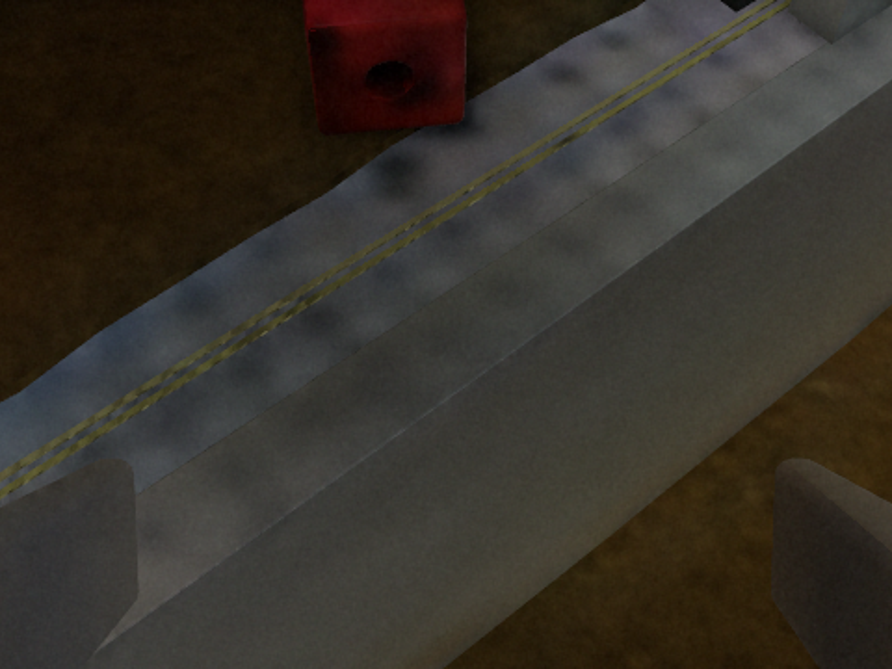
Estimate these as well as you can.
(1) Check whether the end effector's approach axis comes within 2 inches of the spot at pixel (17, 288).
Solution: no
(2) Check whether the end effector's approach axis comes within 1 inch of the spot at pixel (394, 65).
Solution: no
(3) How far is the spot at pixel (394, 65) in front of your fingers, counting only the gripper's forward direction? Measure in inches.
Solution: 5.1 inches
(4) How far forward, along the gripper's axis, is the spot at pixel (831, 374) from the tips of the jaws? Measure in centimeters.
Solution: 37.1 centimeters
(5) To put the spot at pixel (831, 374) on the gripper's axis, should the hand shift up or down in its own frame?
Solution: down
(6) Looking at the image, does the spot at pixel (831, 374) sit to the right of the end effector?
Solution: yes
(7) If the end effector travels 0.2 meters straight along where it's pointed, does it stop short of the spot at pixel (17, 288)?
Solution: no
